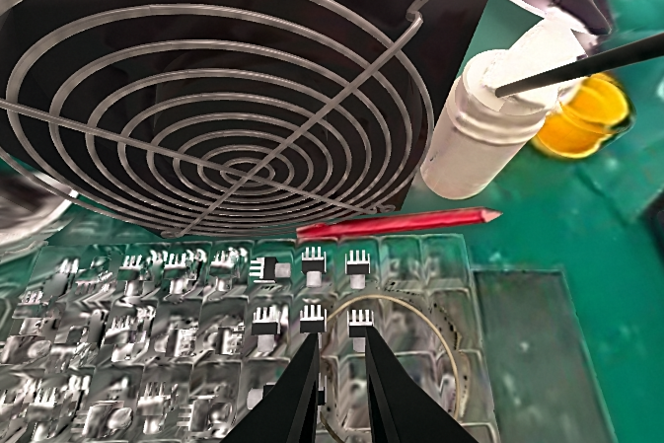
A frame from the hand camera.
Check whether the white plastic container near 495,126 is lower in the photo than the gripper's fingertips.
No.
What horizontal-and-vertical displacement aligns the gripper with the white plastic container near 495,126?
Lining up the fingers on the white plastic container near 495,126 means moving them 0.054 m right and 0.073 m up.
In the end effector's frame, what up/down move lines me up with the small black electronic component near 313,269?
The up/down move of the end effector in its own frame that lines it up with the small black electronic component near 313,269 is 0.014 m up.
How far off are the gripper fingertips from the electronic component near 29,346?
Distance from the claw tips to the electronic component near 29,346 is estimated at 0.123 m.
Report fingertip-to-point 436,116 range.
Measured from the fingertips, point 436,116 is 0.083 m away.
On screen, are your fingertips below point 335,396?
No.
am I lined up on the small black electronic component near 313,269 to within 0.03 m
Yes
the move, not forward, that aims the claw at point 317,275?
Depth aside, aligning with point 317,275 needs a move of 0.010 m left and 0.011 m up.
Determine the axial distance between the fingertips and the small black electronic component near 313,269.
The gripper's remaining advance to be level with the small black electronic component near 313,269 is 0.026 m.
